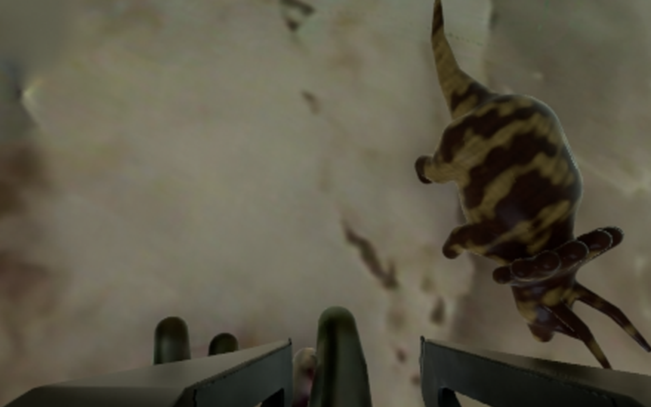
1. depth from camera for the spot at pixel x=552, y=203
4.0 inches
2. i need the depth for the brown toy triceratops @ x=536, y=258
3.9 inches
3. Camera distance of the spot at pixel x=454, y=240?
5.0 inches
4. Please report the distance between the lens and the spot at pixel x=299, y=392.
4.1 inches
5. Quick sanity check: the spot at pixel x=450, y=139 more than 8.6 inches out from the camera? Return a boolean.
false
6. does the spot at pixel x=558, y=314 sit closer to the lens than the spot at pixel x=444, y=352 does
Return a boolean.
false
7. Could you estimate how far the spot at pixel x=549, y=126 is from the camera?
4.2 inches
